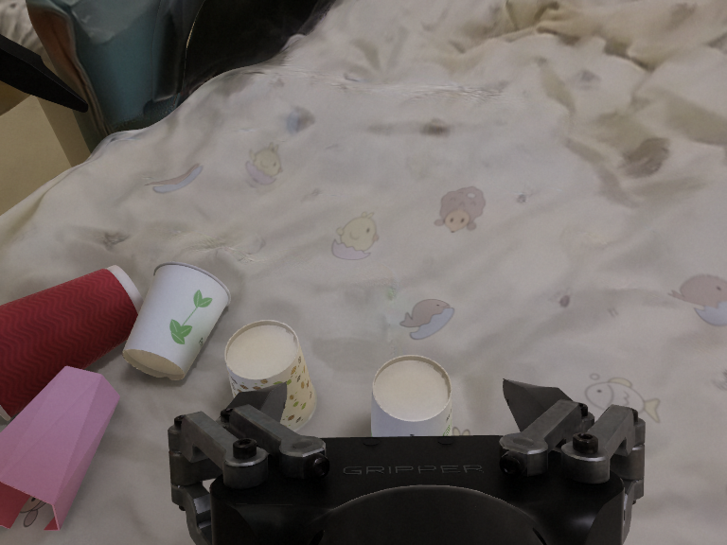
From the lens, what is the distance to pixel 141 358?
42.3 cm

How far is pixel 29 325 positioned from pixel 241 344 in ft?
0.55

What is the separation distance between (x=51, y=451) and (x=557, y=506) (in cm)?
34.2

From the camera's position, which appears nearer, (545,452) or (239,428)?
(545,452)

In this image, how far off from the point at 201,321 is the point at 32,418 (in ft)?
0.44

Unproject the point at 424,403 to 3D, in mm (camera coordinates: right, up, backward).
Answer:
(39, -84, -325)

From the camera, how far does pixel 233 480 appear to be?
11.1 cm

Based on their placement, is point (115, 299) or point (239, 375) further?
point (115, 299)

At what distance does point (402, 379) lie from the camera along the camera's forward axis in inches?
13.31

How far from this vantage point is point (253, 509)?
10.5 centimetres

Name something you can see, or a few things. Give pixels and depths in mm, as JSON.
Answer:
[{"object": "white paper cup", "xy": [186, 304], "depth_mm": 421}, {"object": "pink faceted plastic cup", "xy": [69, 413], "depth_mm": 354}]

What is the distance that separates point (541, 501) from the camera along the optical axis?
0.343ft

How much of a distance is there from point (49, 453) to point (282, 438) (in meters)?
0.29

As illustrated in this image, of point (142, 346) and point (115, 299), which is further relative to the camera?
point (115, 299)

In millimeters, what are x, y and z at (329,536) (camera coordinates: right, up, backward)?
(-6, -44, -84)

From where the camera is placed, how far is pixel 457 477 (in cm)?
11.6

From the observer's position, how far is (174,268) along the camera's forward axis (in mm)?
433

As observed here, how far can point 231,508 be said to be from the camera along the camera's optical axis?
0.11 m
